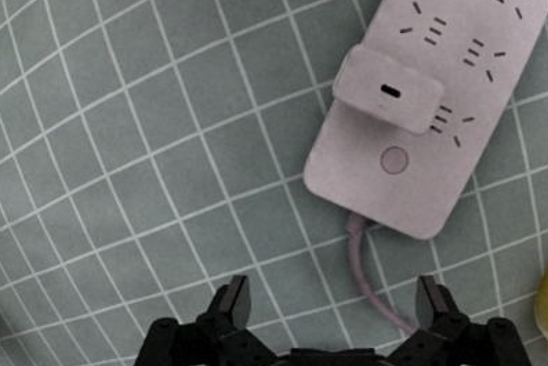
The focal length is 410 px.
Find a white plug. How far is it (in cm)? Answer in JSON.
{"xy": [405, 97], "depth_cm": 17.1}
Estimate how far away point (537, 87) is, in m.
0.239
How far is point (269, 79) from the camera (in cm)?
23.8
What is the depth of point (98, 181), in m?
0.257
